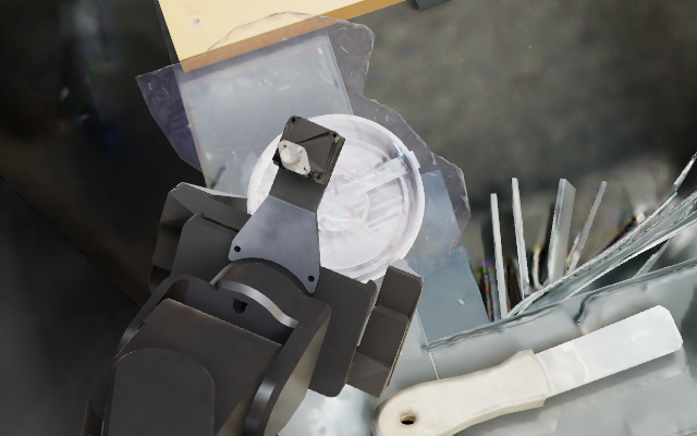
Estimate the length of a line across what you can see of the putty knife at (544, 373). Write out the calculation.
Physical span ≈ 18.6 cm
Edges: (371, 430), (678, 330)
Span in pixels = √((678 − 371)² + (430 − 330)²) = 323 px
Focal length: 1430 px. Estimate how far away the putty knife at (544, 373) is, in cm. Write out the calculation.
Depth = focal length × physical span ÷ span in pixels = 1430 × 18.6 ÷ 323 = 82.3 cm
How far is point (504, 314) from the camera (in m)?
1.11
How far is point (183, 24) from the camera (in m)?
0.88
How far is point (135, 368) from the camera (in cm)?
57.8
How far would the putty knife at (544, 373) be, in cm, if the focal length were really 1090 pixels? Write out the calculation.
Depth = focal length × physical span ÷ span in pixels = 1090 × 18.6 ÷ 323 = 62.8 cm
